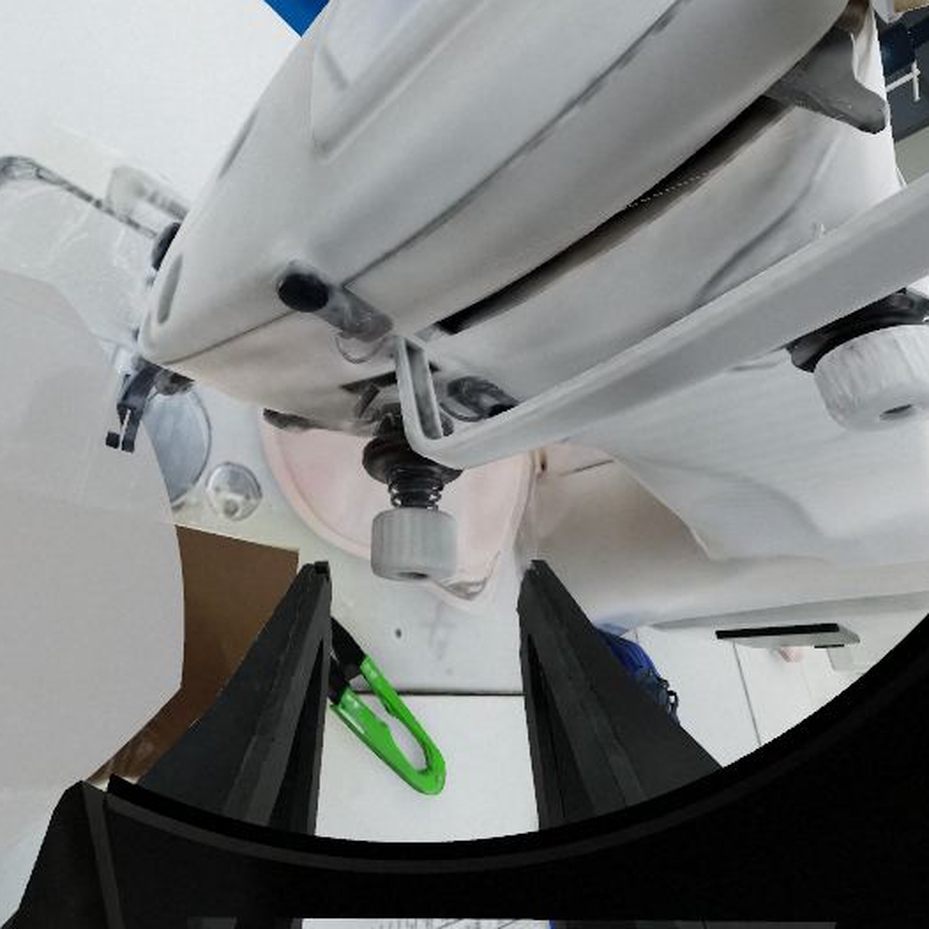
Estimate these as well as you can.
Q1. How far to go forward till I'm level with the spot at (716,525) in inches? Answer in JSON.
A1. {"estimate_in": 2.8}

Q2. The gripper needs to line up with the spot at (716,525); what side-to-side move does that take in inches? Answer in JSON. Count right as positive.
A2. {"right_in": 4.7}

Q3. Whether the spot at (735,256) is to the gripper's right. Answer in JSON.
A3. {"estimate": true}

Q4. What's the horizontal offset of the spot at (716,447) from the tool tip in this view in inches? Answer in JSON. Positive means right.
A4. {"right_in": 3.0}

